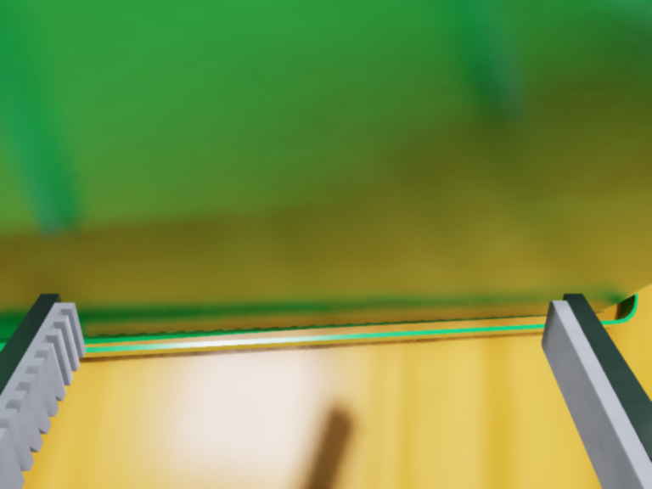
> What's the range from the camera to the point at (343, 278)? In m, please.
0.166m
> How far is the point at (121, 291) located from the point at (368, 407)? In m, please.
0.083m
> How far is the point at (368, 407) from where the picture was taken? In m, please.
0.198m
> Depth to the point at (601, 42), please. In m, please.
0.096m
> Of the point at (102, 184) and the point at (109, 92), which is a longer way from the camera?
the point at (102, 184)
